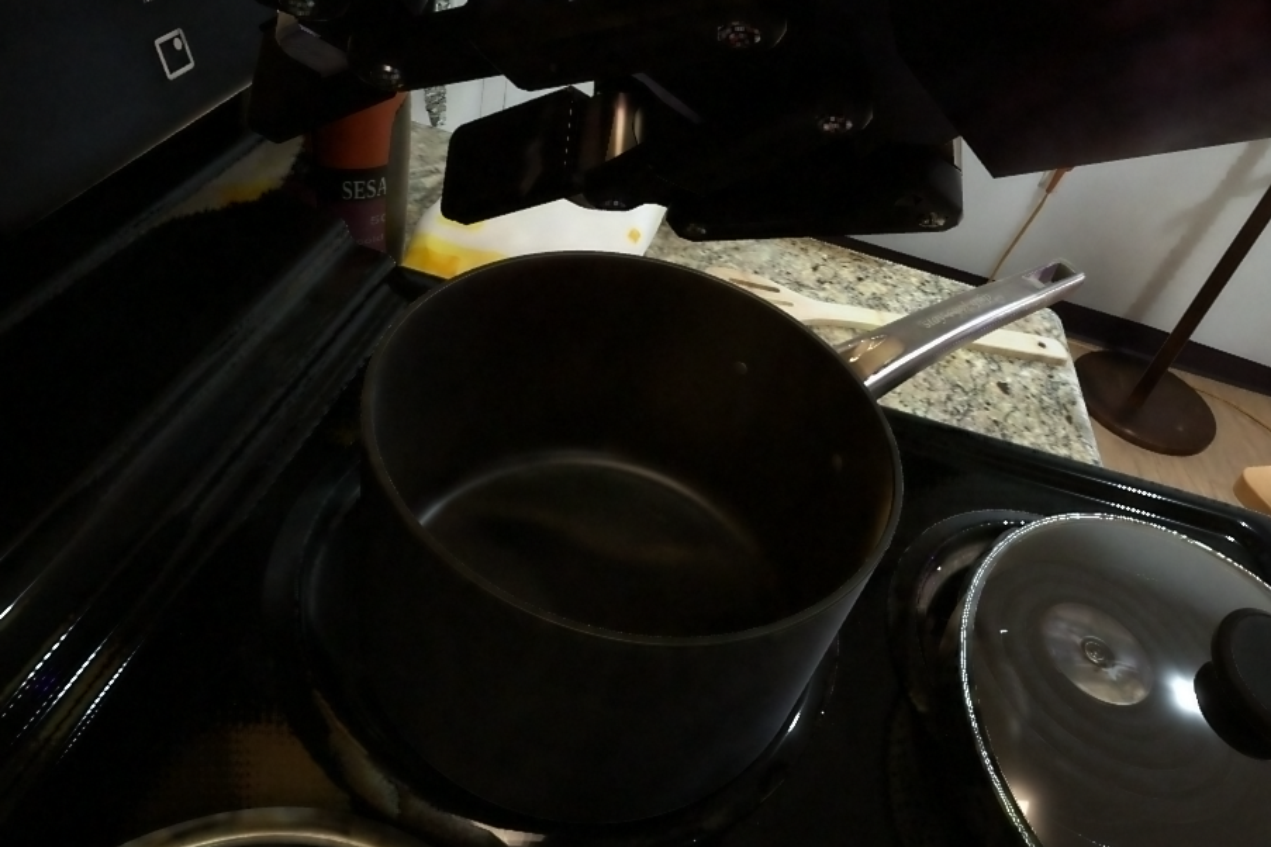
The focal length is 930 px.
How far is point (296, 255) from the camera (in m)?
0.47
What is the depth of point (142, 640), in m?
0.33
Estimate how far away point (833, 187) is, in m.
0.18
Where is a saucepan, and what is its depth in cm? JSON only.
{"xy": [641, 462], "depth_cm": 43.1}
